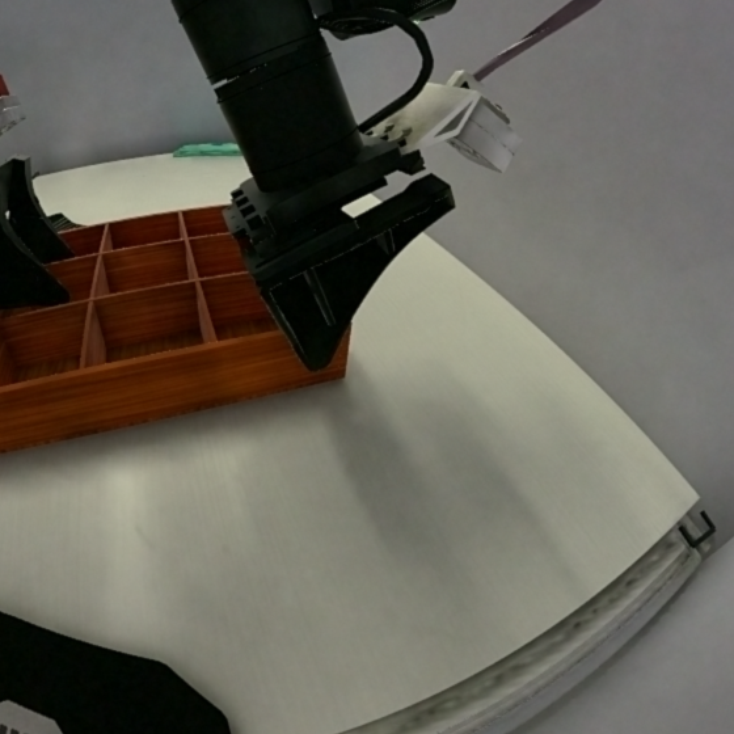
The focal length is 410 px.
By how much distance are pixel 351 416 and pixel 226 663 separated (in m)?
0.17

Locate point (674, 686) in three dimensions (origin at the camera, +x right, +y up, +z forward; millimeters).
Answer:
(113, -116, 89)

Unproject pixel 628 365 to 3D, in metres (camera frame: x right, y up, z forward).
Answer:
(0.228, 0.000, 0.312)

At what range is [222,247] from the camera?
36.6 centimetres

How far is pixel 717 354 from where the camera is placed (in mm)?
230

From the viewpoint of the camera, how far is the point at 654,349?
0.933 feet

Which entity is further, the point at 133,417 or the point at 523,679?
the point at 133,417

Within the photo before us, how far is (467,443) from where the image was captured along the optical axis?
0.27 m

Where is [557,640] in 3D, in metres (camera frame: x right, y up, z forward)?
(0.108, -0.153, 0.180)

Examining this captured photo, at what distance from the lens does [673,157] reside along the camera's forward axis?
0.23 metres

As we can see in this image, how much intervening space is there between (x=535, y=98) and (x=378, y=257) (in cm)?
30.1

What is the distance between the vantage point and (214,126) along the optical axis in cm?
89.0

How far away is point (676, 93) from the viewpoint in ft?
0.66

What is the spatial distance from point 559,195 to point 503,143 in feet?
0.65

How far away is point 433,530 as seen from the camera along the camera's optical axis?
8.45 inches

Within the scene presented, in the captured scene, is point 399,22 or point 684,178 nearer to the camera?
point 399,22

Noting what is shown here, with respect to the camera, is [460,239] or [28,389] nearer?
[28,389]

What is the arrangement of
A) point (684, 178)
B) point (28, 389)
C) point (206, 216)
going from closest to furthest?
1. point (28, 389)
2. point (684, 178)
3. point (206, 216)

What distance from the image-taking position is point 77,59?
615 mm

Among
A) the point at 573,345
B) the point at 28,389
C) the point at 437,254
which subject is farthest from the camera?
the point at 437,254

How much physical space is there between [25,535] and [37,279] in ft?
0.65

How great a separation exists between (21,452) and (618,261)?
0.48 metres

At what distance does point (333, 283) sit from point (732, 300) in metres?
0.28
